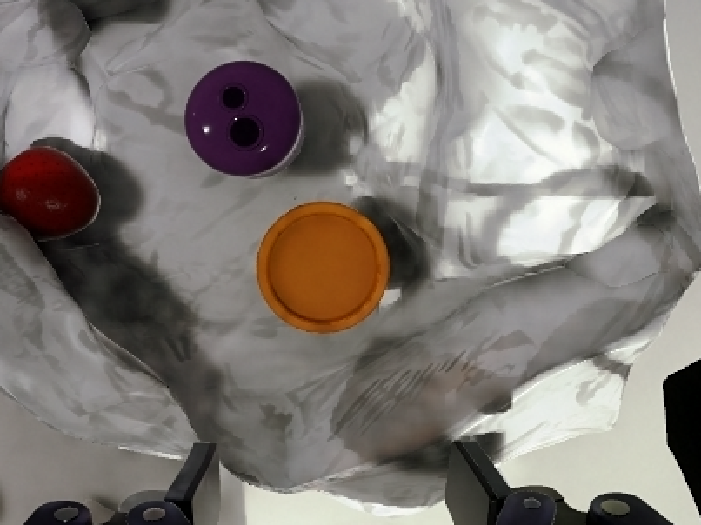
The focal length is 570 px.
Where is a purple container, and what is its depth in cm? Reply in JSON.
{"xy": [258, 127], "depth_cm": 20.0}
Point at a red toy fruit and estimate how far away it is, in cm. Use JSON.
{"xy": [42, 192], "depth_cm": 22.5}
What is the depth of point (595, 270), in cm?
20.7
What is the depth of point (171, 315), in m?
0.270
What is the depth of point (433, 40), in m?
0.244
